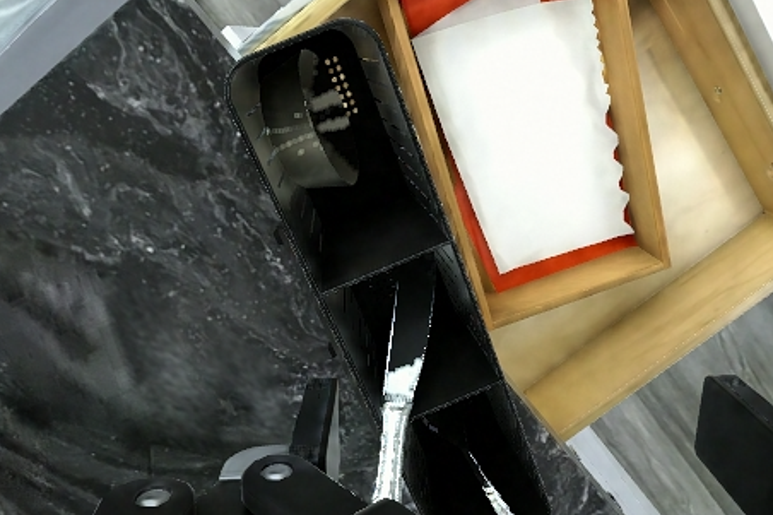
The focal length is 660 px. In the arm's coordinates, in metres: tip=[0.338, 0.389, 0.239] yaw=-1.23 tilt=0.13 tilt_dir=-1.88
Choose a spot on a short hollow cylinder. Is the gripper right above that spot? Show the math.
Short hollow cylinder: pixel (298, 127)
Where the gripper would land: (406, 201)
Error right in the image ≈ -0.053 m
Error up in the image ≈ 0.048 m
Image right, in the arm's axes = (cos(yaw), sin(yaw)) = (cos(-1.23), sin(-1.23)) = (0.334, -0.942)
Image up, in the arm's axes = (-sin(yaw), cos(yaw)) = (0.942, 0.334)
Move = error right × image right + error up × image up = -0.053 × (0.334, -0.942) + 0.048 × (0.942, 0.334) = (0.028, 0.066) m
New position = tip + move = (0.338, 0.389) + (0.028, 0.066) = (0.366, 0.455) m
Distance to move = √(0.028² + 0.066²) = 0.072 m
Lined up (within 0.02 m)? 0.072 ≥ 0.02, so no
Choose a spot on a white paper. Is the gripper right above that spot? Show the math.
White paper: pixel (527, 141)
Where the gripper would land: (406, 201)
Error right in the image ≈ 0.118 m
Error up in the image ≈ 0.006 m
Image right, in the arm's axes = (cos(yaw), sin(yaw)) = (cos(-1.23), sin(-1.23)) = (0.334, -0.942)
Image up, in the arm's axes = (-sin(yaw), cos(yaw)) = (0.942, 0.334)
Move = error right × image right + error up × image up = 0.118 × (0.334, -0.942) + 0.006 × (0.942, 0.334) = (0.045, -0.109) m
New position = tip + move = (0.338, 0.389) + (0.045, -0.109) = (0.383, 0.280) m
Distance to move = √(0.045² + (-0.109)²) = 0.118 m
Lined up (within 0.02 m)? 0.118 ≥ 0.02, so no
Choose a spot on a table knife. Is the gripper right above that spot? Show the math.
Table knife: pixel (419, 296)
Where the gripper would land: (406, 201)
Error right in the image ≈ 0.001 m
Error up in the image ≈ -0.036 m
Image right, in the arm's axes = (cos(yaw), sin(yaw)) = (cos(-1.23), sin(-1.23)) = (0.334, -0.942)
Image up, in the arm's axes = (-sin(yaw), cos(yaw)) = (0.942, 0.334)
Move = error right × image right + error up × image up = 0.001 × (0.334, -0.942) + (-0.036) × (0.942, 0.334) = (-0.034, -0.013) m
New position = tip + move = (0.338, 0.389) + (-0.034, -0.013) = (0.304, 0.376) m
Distance to move = √((-0.034)² + (-0.013)²) = 0.036 m
Lined up (within 0.02 m)? 0.036 ≥ 0.02, so no
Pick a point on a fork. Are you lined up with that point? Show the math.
Fork: pixel (445, 423)
Where the gripper would land: (406, 201)
Error right in the image ≈ 0.020 m
Error up in the image ≈ -0.122 m
Image right, in the arm's axes = (cos(yaw), sin(yaw)) = (cos(-1.23), sin(-1.23)) = (0.334, -0.942)
Image up, in the arm's axes = (-sin(yaw), cos(yaw)) = (0.942, 0.334)
Move = error right × image right + error up × image up = 0.020 × (0.334, -0.942) + (-0.122) × (0.942, 0.334) = (-0.108, -0.060) m
New position = tip + move = (0.338, 0.389) + (-0.108, -0.060) = (0.230, 0.329) m
Distance to move = √((-0.108)² + (-0.060)²) = 0.124 m
Lined up (within 0.02 m)? 0.124 ≥ 0.02, so no
